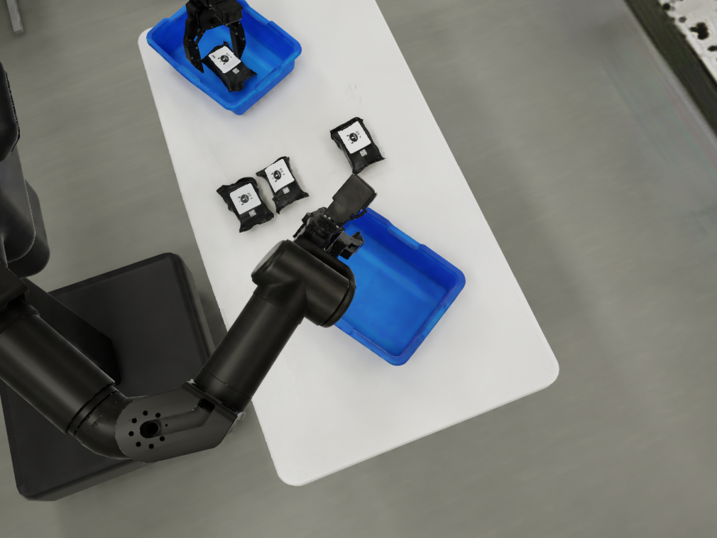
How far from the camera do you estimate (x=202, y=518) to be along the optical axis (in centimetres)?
195.2

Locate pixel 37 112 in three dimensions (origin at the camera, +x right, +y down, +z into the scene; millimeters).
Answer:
(-1232, -600, 2483)

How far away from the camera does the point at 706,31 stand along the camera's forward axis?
245.2 centimetres

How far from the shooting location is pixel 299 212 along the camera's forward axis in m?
1.45

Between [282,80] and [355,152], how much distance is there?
0.960 ft

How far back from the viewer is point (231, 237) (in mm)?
1435

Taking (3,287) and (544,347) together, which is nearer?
(3,287)

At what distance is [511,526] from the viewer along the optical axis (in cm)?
190.0

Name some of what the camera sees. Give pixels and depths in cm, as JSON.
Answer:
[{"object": "black packet", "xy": [223, 64], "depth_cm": 153.9}]

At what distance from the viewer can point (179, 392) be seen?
773mm

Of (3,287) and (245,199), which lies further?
(245,199)

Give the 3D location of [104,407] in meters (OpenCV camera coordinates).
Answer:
(-0.314, 0.170, 0.799)

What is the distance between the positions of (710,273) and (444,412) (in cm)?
133.1

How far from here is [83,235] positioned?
2.29 metres

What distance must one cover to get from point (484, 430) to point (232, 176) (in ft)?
3.63

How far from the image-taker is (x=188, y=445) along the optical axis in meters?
0.76

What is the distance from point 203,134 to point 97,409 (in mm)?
884

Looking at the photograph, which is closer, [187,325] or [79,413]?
[79,413]
